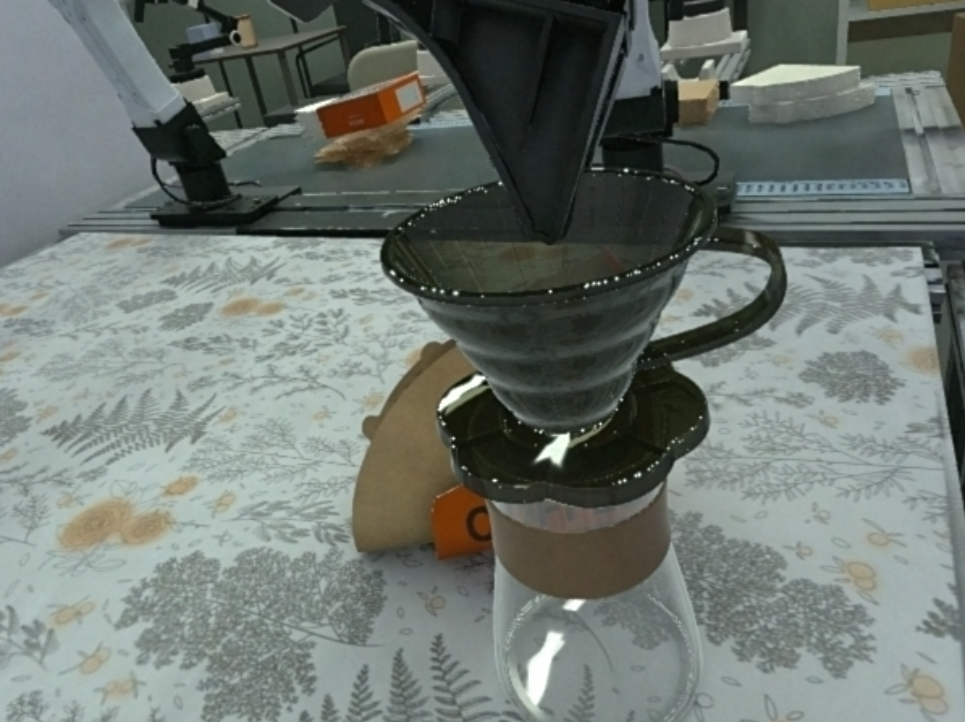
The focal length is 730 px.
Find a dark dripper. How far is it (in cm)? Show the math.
Location: (590, 369)
Edges: (477, 369), (785, 265)
Size in pixels = √((785 − 477)² + (369 − 265)²) = 325 px
Actual size ≈ 9.6 cm
Depth = focal length × actual size ÷ size in pixels = 730 × 9.6 ÷ 325 = 21.6 cm
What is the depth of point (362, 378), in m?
0.588
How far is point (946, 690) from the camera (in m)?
0.290
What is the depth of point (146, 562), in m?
0.440
